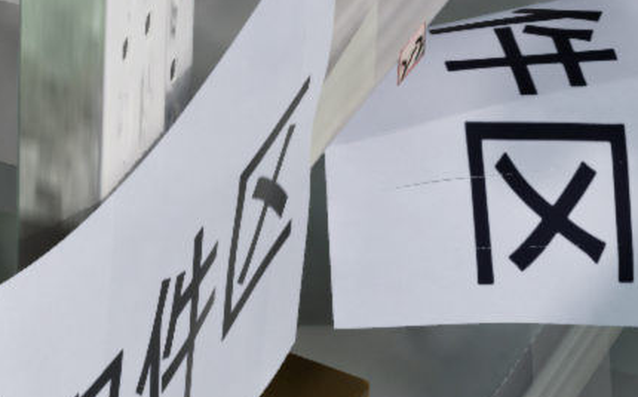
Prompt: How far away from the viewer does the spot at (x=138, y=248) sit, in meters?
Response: 1.47

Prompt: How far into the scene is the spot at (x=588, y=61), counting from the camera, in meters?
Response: 1.99

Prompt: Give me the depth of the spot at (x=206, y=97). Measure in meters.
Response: 1.50

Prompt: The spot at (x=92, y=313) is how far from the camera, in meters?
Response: 1.44

